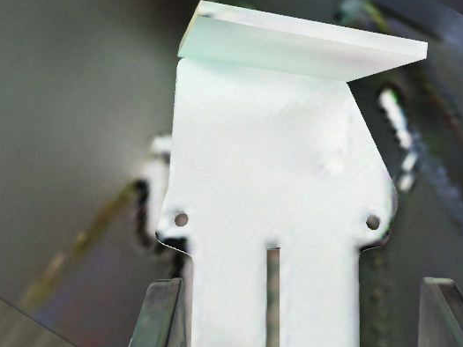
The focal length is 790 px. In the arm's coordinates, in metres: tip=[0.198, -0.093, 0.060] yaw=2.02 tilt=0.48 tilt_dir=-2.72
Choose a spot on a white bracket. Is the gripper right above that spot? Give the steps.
White bracket: at (264, 146)
Where the gripper would land: (297, 313)
Error right in the picture ≈ -0.009 m
Error up in the picture ≈ 0.043 m
Picture right, in the arm's axes = (cos(yaw), sin(yaw)) = (cos(2.02), sin(2.02)) = (-0.434, 0.901)
Picture up, in the arm's axes = (-sin(yaw), cos(yaw)) = (-0.901, -0.434)
Move = error right × picture right + error up × picture up = -0.009 × (-0.434, 0.901) + 0.043 × (-0.901, -0.434) = (-0.035, -0.027) m
Goal = tip + move = (0.198, -0.093) + (-0.035, -0.027) = (0.163, -0.120) m
Distance to move = √((-0.035)² + (-0.027)²) = 0.044 m
Lined up (within 0.02 m)? 0.044 ≥ 0.02, so no
